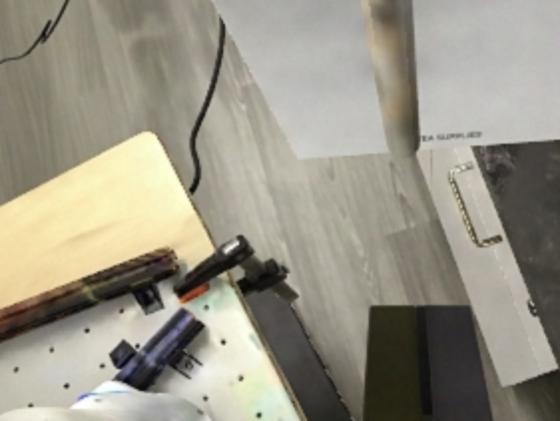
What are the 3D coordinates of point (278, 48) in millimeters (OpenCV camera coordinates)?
(0, -46, 201)

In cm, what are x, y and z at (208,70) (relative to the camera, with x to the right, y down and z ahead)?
(-17.4, -35.7, 183.0)

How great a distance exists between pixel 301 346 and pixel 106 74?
891mm

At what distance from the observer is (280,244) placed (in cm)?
166.0

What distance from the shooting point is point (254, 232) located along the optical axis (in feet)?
5.520

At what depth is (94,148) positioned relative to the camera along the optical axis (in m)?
1.833

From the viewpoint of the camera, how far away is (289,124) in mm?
252

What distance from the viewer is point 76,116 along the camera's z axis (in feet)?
6.131

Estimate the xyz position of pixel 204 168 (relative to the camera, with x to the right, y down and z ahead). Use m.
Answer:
(-0.176, -0.103, 1.756)

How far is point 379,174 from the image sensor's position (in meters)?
1.655

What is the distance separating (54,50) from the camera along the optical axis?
1.938 m

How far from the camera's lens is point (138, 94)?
6.073 feet

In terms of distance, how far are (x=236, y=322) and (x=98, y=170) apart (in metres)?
0.235

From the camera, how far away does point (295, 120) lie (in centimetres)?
24.9
